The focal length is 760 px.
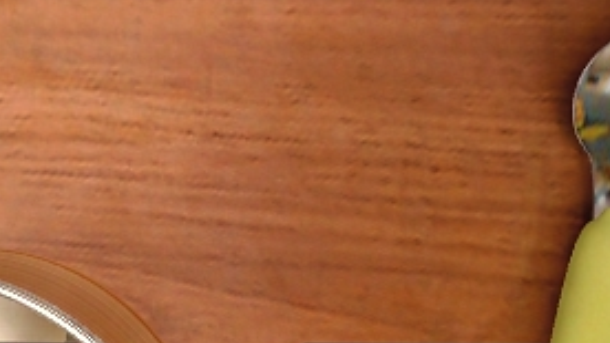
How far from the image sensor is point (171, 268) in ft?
0.728

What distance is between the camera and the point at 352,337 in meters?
0.225

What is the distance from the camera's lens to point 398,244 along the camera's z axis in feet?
0.720

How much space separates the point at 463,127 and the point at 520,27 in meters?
0.030

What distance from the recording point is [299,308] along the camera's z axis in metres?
0.223

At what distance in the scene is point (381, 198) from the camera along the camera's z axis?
21.7 cm

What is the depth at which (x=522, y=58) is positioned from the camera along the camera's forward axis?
0.209 meters

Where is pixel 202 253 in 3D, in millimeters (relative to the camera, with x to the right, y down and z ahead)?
(-30, 24, 221)

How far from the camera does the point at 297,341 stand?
0.225 meters

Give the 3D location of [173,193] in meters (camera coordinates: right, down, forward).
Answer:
(-0.038, 0.006, 0.218)

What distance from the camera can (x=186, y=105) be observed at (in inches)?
8.38

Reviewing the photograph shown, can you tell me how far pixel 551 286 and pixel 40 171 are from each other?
146mm

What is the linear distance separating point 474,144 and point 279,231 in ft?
0.190

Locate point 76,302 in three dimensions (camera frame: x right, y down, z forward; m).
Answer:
(-0.043, 0.025, 0.140)

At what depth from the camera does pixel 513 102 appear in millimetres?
212

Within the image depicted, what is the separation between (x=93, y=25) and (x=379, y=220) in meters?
0.097
